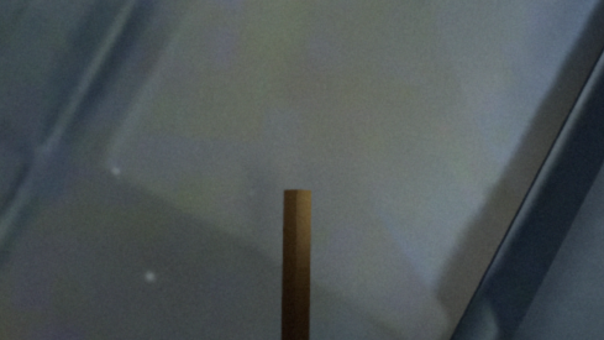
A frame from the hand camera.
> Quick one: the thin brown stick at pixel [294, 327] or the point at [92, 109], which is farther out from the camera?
point at [92, 109]
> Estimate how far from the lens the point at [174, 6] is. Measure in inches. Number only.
6.5
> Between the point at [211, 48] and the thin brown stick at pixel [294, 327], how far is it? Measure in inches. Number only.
2.9
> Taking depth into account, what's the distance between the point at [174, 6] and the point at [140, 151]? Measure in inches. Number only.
1.3
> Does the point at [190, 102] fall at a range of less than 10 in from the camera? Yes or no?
yes
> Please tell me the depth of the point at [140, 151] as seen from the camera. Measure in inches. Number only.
6.3
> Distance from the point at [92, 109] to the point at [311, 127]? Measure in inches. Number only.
1.9
